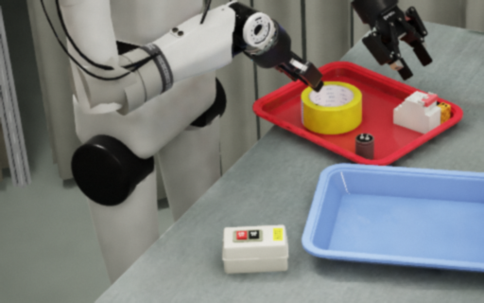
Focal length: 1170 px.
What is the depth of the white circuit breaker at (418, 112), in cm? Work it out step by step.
Physical size ≈ 8.5 cm
Opposite edges: (393, 112), (440, 112)
Apparent size = 440 − 393 = 47 px
Depth = focal length × physical size ÷ apparent size = 1170 × 8.5 ÷ 47 = 211.6 cm
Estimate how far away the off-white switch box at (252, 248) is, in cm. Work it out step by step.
Physical size ≈ 9.9 cm
Opposite edges: (222, 250), (288, 247)
Apparent size = √((288 − 222)² + (250 − 247)²) = 66 px
Depth = focal length × physical size ÷ apparent size = 1170 × 9.9 ÷ 66 = 175.5 cm
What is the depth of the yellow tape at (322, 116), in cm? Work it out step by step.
Physical size ≈ 10.8 cm
Opposite edges: (301, 107), (362, 107)
Apparent size = 362 − 301 = 61 px
Depth = focal length × physical size ÷ apparent size = 1170 × 10.8 ÷ 61 = 207.1 cm
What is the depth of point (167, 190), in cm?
233.2
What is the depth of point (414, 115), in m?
2.075
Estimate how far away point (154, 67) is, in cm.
182.6
